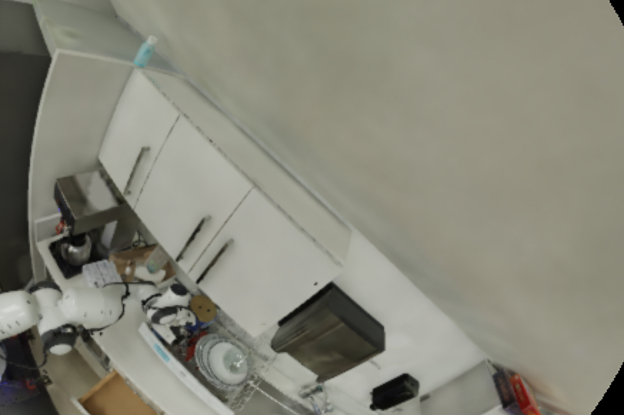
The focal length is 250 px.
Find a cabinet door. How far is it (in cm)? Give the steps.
Location: (276, 257)
Endpoints: (220, 230), (300, 304)
Span in pixels = sqrt((300 - 220)^2 + (304 - 230)^2) = 109 px
Physical span ≈ 34.0 cm
Depth = focal length * physical span / span in pixels = 250 * 34.0 / 109 = 78.0 cm
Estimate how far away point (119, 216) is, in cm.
91.5
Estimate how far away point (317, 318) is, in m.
0.879
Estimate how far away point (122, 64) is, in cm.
69.0
